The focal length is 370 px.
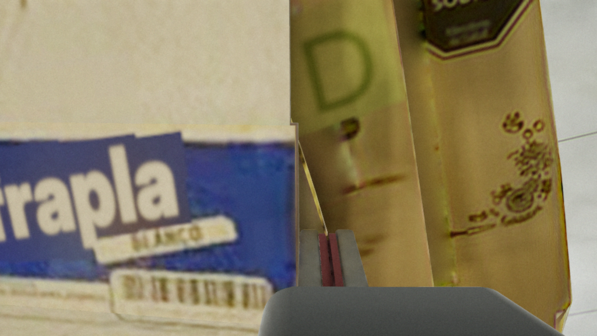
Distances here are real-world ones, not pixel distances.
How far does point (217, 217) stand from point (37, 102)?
0.081 m

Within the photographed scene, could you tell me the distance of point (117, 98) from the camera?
0.137 metres

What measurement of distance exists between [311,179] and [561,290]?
24.0 centimetres

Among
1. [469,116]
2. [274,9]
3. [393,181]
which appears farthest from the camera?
[469,116]

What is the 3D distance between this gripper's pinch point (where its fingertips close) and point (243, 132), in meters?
0.052

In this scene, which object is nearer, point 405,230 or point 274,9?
point 274,9

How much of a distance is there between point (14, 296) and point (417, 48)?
0.819 ft

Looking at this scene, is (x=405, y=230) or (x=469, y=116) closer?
(x=405, y=230)

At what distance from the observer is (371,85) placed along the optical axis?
0.165m

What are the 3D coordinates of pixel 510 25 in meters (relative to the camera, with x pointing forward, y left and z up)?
(0.227, -0.130, 0.087)

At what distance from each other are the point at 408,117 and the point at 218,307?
11.5cm

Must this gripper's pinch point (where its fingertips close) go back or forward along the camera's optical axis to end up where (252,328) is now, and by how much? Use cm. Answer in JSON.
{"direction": "forward", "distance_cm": 3.6}

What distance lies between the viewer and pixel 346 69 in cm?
16.5

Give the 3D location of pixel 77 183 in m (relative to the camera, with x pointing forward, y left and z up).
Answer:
(0.147, 0.087, -0.006)

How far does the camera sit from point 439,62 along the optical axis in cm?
23.6

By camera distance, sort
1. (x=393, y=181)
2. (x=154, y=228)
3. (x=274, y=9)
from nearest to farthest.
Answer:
(x=274, y=9) → (x=154, y=228) → (x=393, y=181)

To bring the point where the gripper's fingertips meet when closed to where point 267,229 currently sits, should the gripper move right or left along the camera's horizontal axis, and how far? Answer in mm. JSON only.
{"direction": "left", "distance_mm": 20}

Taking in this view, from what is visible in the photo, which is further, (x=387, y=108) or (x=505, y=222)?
(x=505, y=222)

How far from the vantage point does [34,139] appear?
145mm

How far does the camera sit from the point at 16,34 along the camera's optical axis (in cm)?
13.6

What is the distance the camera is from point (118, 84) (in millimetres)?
136

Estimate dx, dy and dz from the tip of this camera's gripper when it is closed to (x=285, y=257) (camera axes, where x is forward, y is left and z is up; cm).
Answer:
(2.7, 1.4, -0.7)

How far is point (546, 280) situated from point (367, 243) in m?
0.182

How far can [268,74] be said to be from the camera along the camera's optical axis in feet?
0.420

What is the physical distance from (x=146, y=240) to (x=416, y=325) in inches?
5.54

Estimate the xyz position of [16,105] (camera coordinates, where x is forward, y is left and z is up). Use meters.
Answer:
(0.143, 0.108, 0.024)

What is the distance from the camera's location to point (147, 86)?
5.29 inches
